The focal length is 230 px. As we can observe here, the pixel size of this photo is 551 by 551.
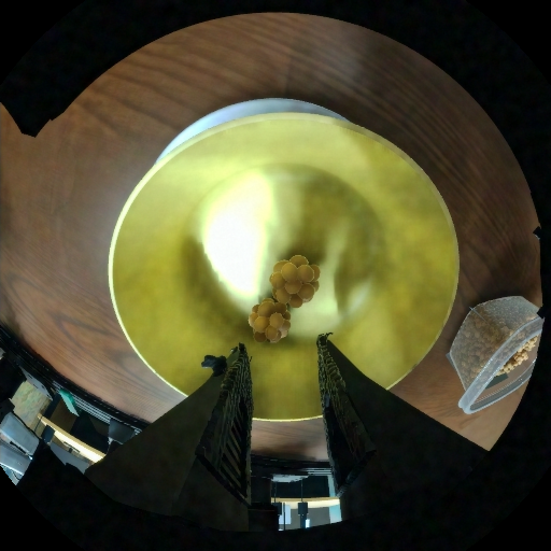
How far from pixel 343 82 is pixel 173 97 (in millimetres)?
100

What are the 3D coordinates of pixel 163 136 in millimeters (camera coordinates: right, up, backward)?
(-68, 85, -111)

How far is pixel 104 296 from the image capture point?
0.544 feet

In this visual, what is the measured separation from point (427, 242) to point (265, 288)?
2.97 inches

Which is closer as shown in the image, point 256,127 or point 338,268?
point 256,127

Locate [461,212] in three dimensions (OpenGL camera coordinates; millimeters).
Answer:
(141, 48, -131)

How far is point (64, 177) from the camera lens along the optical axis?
0.11 meters

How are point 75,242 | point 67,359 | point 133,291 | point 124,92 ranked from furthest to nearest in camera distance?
point 67,359 > point 75,242 > point 124,92 > point 133,291

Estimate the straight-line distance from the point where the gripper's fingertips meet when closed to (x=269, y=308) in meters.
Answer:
0.02

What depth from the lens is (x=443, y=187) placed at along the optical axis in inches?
4.86

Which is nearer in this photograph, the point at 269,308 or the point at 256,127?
the point at 256,127

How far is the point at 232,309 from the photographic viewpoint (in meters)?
0.12

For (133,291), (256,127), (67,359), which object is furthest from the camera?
(67,359)

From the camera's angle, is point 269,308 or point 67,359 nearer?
point 269,308

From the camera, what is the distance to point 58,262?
0.488ft

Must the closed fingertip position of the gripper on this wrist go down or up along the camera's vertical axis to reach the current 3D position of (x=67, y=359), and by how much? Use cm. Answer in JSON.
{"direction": "down", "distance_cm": 8.7}

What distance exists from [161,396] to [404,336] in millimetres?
279

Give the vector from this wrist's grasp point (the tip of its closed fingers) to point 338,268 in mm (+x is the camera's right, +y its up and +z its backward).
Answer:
(27, 39, -9)

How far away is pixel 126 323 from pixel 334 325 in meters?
0.10

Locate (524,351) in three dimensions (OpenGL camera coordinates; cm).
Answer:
(30.7, -9.3, -15.1)

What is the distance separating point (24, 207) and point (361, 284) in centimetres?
29.7

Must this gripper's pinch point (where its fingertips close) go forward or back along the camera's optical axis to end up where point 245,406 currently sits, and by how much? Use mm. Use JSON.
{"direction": "back", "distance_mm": 23}

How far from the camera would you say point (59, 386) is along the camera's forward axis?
24.0 cm

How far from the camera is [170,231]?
80 millimetres

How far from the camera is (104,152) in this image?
0.11 meters

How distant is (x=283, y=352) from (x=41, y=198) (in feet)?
0.78

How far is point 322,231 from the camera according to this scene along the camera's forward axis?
9.9 cm
